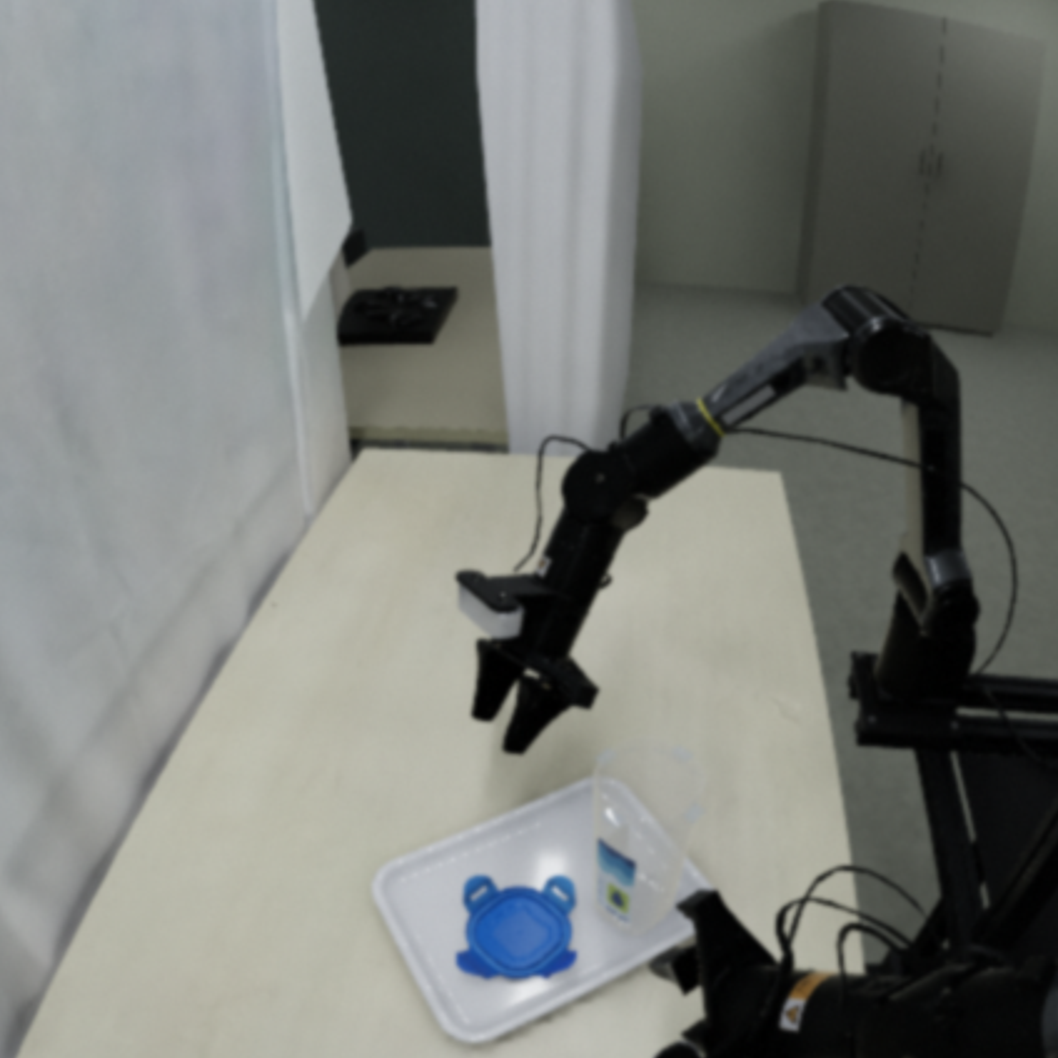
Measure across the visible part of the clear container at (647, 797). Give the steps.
Real size ≈ 7.1 cm
Edges: (594, 835), (690, 835)
Size in pixels = 690 − 594 = 96 px
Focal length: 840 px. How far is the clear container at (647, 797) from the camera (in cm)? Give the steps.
Distance = focal length × real size / size in pixels = 840 × 7.1 / 96 = 62.1 cm
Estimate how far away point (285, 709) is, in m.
0.87
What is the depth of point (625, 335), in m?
1.31
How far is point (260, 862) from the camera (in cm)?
71.2
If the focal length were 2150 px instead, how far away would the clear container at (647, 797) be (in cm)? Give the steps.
Distance = focal length × real size / size in pixels = 2150 × 7.1 / 96 = 159.0 cm
